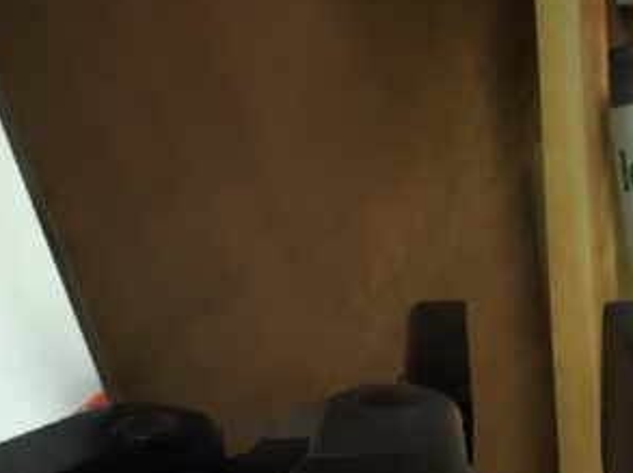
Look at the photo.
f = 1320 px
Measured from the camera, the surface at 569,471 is 206 millimetres away.
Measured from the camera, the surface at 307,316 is 166 millimetres away.
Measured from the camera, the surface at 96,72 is 138 millimetres away.
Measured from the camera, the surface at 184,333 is 147 millimetres away.
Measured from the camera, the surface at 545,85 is 204 millimetres away.
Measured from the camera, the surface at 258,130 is 160 millimetres away.
